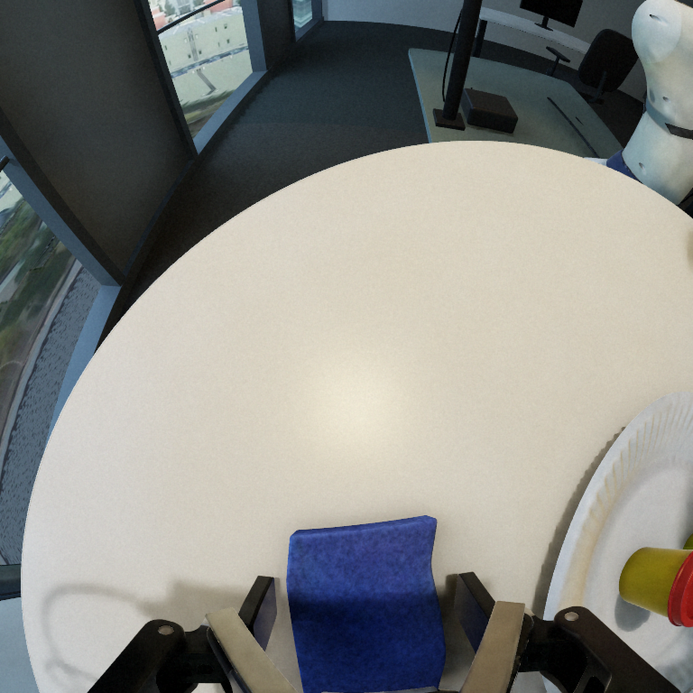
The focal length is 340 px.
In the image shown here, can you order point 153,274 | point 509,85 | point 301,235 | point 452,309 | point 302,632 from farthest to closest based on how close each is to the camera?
point 153,274 > point 509,85 > point 301,235 > point 452,309 > point 302,632

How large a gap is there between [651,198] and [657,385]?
0.807 feet

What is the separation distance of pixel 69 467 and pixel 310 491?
0.497 ft

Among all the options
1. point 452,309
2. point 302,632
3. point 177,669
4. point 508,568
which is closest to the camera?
point 177,669

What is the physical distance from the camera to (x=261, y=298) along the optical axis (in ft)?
0.64

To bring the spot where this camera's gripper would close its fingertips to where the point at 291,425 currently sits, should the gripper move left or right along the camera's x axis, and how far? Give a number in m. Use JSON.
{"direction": "left", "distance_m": 0.036}

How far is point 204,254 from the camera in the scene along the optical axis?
0.684 ft

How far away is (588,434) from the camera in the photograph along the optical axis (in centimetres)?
16.0

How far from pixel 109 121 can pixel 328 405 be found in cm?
173.5

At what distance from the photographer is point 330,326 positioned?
18.7 centimetres

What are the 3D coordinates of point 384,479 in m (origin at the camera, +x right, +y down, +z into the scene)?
(0.018, 0.064, 0.155)

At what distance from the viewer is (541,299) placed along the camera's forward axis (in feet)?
0.64

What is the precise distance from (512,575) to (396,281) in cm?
17.6

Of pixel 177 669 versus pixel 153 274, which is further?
pixel 153 274

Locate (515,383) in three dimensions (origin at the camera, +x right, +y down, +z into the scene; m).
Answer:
(0.094, 0.021, 0.173)

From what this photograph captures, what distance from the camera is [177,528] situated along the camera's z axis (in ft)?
0.47

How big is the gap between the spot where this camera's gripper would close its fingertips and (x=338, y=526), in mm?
32

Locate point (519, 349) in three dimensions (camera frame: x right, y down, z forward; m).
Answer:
(0.100, 0.002, 0.181)

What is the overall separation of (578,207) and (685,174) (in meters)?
0.23

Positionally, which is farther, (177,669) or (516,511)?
(516,511)

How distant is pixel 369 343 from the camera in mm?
183

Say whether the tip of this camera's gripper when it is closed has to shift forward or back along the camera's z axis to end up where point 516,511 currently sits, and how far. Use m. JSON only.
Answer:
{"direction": "forward", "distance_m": 0.019}

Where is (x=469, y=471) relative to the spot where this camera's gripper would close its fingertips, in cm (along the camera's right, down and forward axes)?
(5.3, -4.5, 2.8)

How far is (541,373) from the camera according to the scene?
17.5 cm

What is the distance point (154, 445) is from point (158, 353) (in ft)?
0.18

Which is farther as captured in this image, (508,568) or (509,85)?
(509,85)

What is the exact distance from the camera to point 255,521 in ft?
0.48
